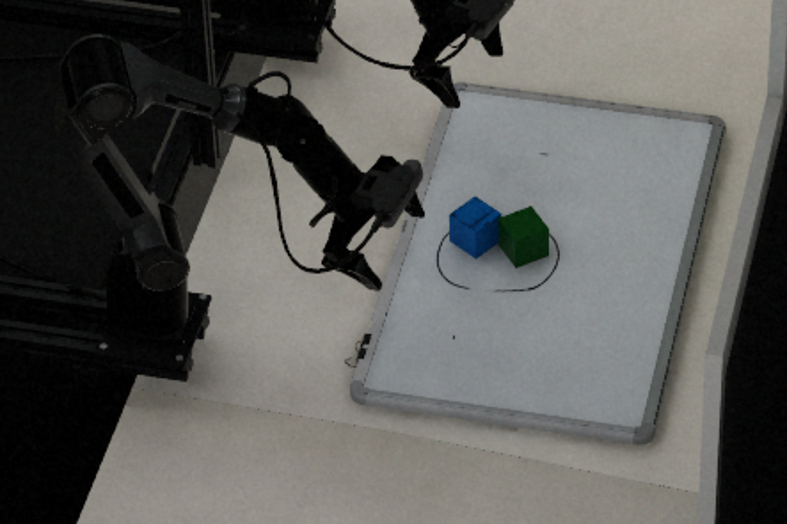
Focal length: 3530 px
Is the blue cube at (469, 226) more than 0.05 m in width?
yes
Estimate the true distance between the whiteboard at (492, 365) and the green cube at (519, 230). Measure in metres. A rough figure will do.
0.2 m
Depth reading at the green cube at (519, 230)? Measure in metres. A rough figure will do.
Depth: 4.4 m.
